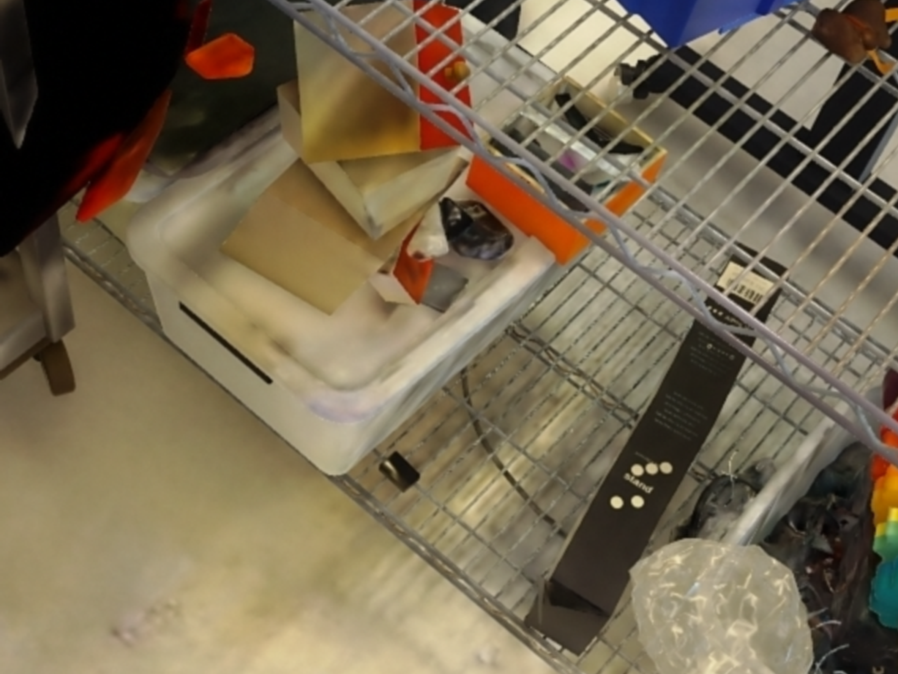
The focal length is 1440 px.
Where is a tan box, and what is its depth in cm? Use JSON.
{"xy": [300, 220], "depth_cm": 124.9}
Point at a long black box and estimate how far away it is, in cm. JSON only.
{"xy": [572, 583], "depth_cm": 126.6}
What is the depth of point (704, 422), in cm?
138.0
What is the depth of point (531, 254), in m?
1.391
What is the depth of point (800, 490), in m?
1.437
